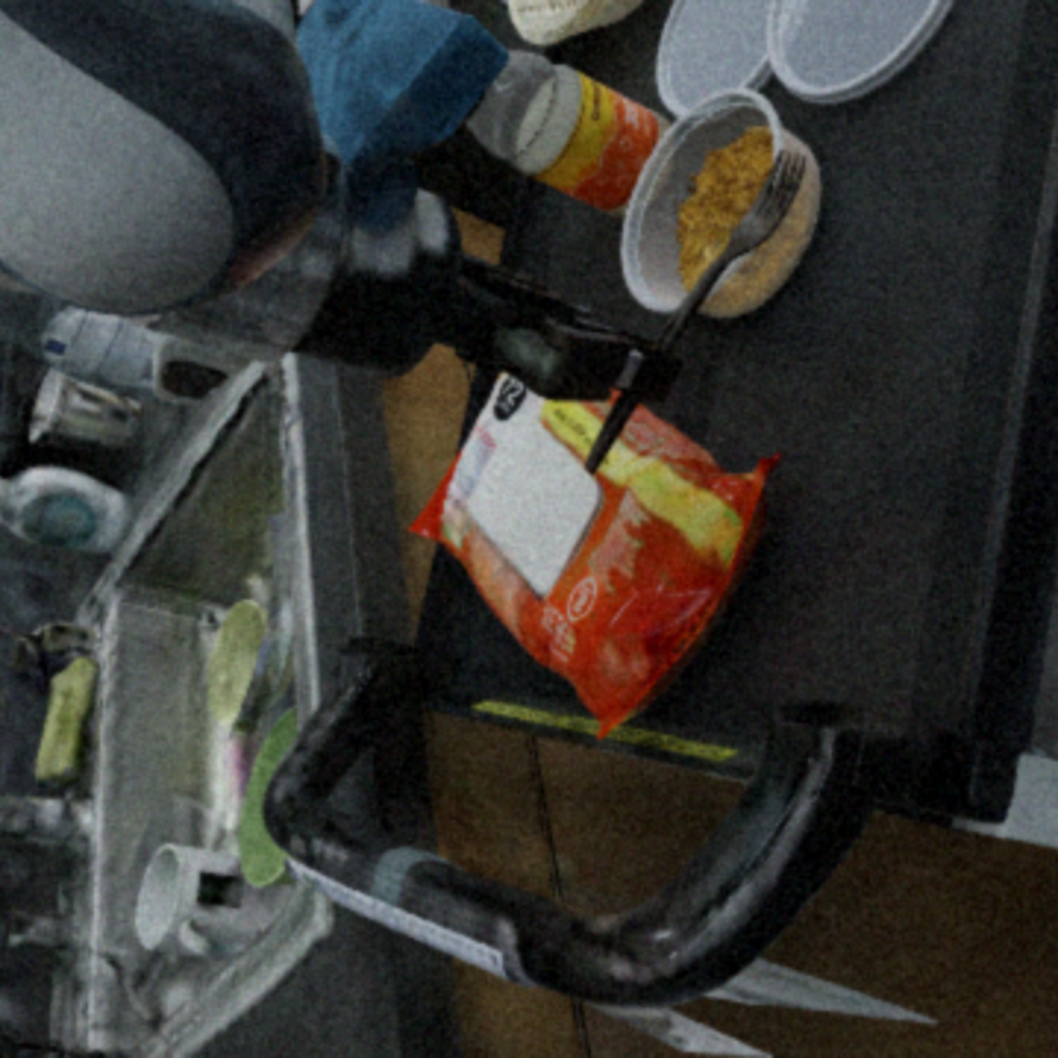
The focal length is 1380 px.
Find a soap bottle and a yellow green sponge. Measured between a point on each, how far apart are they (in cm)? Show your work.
Soap bottle: pixel (42, 501), depth ≈ 131.0 cm
Yellow green sponge: pixel (63, 715), depth ≈ 128.9 cm
Difference across the image ≈ 20.3 cm
Depth difference = 131.0 − 128.9 = 2.1 cm
Distance = √(difference across the image² + depth difference²) = √(20.3² + 2.1²) = 20.4 cm
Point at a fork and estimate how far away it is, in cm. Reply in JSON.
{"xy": [759, 227], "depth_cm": 60.8}
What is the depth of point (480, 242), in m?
1.316
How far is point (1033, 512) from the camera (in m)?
0.541
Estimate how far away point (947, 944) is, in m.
1.108
